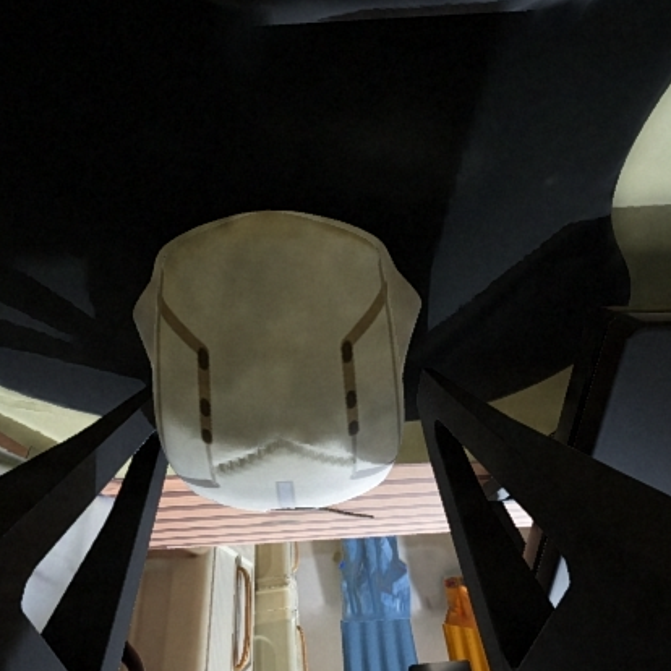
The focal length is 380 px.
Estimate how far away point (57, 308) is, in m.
0.09
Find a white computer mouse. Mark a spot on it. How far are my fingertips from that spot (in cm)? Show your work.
Where the fingertips would meet: pixel (297, 390), depth ≈ 11.5 cm
White computer mouse: pixel (224, 328), depth ≈ 6.5 cm
Forward = object depth − fingertip depth = 6.5 − 11.5 = -5.0 cm
Right of the fingertips ≈ -1.1 cm
Down from the fingertips ≈ -2.3 cm
Total distance = √(forward² + right² + down²) = √((-5.0)² + (-1.1)² + (-2.3)²) = 5.6 cm
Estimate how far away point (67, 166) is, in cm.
6.1
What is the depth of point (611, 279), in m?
0.09
